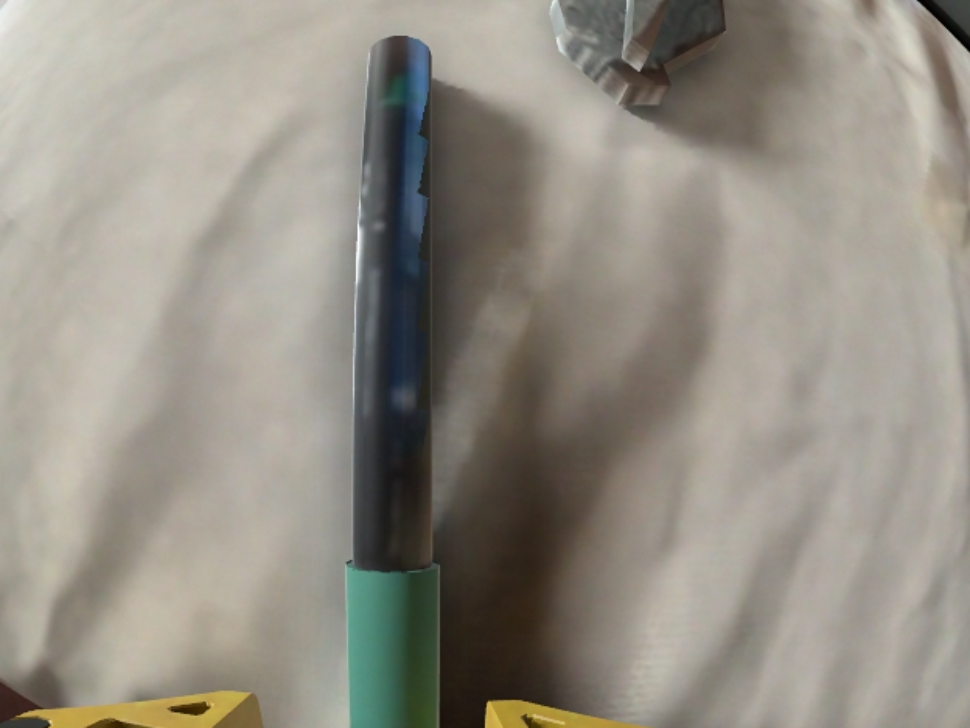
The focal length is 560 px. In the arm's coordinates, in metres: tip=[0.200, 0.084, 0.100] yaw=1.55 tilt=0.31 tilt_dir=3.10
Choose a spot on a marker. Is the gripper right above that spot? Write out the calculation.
Marker: pixel (403, 84)
Going straight down, the gripper lands at: (371, 707)
Gap right in the picture ≈ 0.006 m
Gap up in the picture ≈ 0.112 m
Picture right, in the arm's axes = (cos(yaw), sin(yaw)) = (cos(1.55), sin(1.55)) = (0.021, 1.000)
Picture up, in the arm's axes = (-sin(yaw), cos(yaw)) = (-1.000, 0.021)
Move = gap right * picture right + gap up * picture up = 0.006 * (0.021, 1.000) + 0.112 * (-1.000, 0.021) = (-0.112, 0.008) m
New position = tip + move = (0.200, 0.084) + (-0.112, 0.008) = (0.088, 0.092) m
Distance to move = sqrt((-0.112)^2 + 0.008^2) = 0.112 m
Lined up (within 0.02 m)? 0.112 >= 0.02, so no
